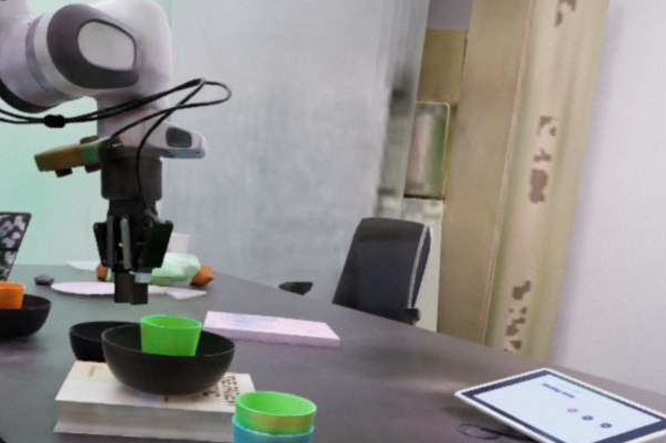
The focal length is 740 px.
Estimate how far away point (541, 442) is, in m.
0.993
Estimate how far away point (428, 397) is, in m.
1.214
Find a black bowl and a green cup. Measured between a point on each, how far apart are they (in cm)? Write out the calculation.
Black bowl: at (178, 375), depth ≈ 88.3 cm
Green cup: at (270, 407), depth ≈ 75.3 cm
Offset in the image plane ≈ 11.0 cm
Depth offset = 88.3 − 75.3 = 13.0 cm
Distance = √(offset in the image plane² + depth offset²) = √(11.0² + 13.0²) = 17.0 cm
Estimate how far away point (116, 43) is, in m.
0.809
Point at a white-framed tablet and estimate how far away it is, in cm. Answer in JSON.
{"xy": [524, 407], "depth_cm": 108.9}
